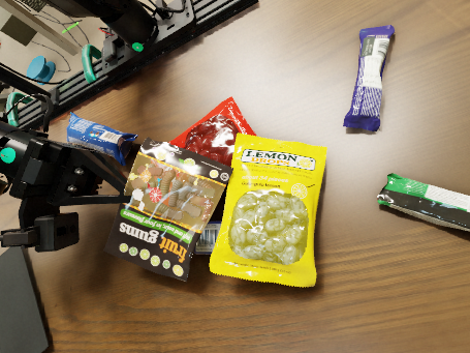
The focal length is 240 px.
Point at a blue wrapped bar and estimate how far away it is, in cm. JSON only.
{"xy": [108, 136], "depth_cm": 38.0}
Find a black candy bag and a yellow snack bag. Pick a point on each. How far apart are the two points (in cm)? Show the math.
Black candy bag: at (165, 207), depth ≈ 28.5 cm
Yellow snack bag: at (258, 232), depth ≈ 25.0 cm
Offset in the image plane ≈ 11.0 cm
Depth offset = 28.5 - 25.0 = 3.5 cm
Total distance = sqrt(offset in the image plane^2 + depth offset^2) = sqrt(11.0^2 + 3.5^2) = 11.5 cm
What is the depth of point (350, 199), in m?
0.27
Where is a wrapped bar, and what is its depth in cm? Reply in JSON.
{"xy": [458, 214], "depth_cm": 22.0}
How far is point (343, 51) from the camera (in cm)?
31.9
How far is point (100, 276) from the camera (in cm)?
37.1
